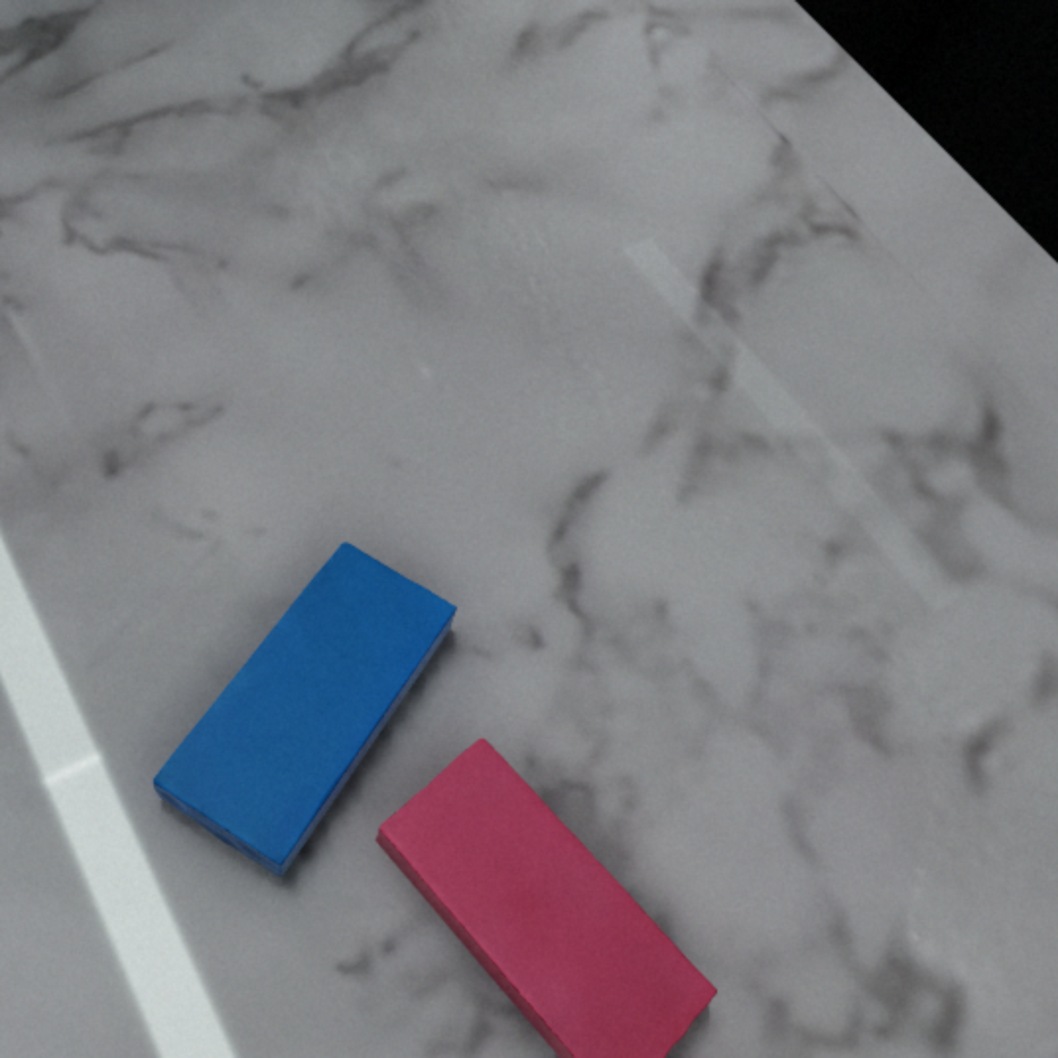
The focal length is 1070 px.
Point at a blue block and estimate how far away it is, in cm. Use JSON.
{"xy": [324, 700], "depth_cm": 14.3}
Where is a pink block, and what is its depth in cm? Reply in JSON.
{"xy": [613, 966], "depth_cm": 13.1}
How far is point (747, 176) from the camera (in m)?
0.23
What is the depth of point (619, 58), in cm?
24.7
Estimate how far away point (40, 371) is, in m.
0.17
